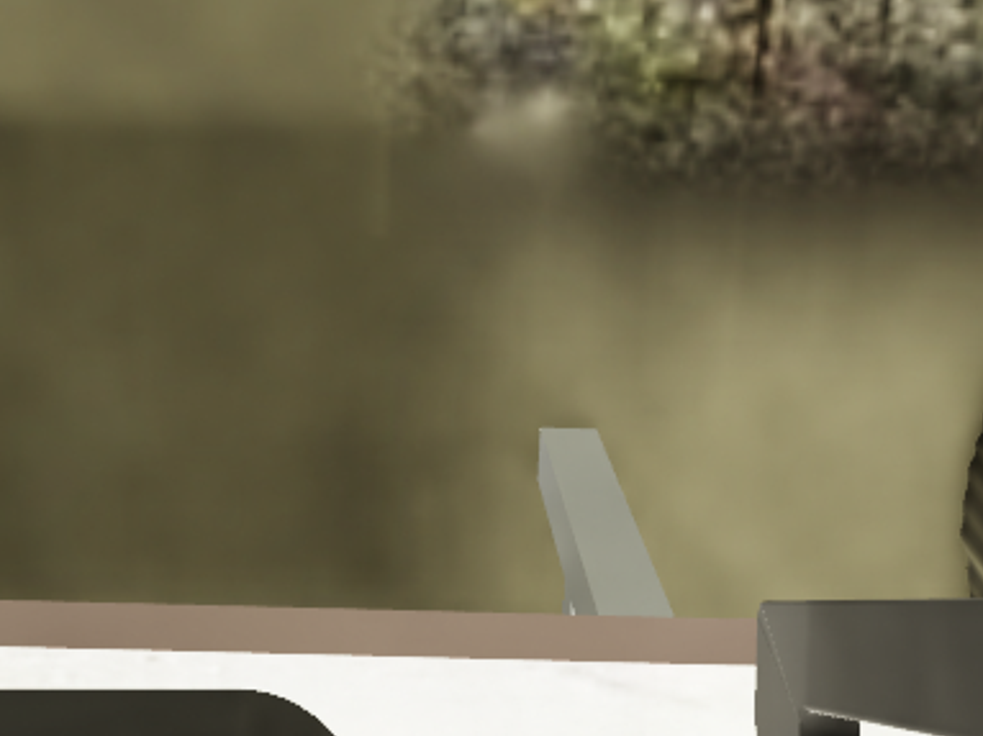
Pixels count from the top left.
How far does the spot at column 437, row 683 sit from the gripper fingertips? (in centimetres) 30.6 centimeters.
Forward distance along the gripper's axis, fingertips to the spot at column 106, row 670? (in centimetres) 27.7 centimeters.
My fingers vs the spot at column 106, row 670: how far apart, left to right? (in centimetres) Left by 8.1 centimeters.
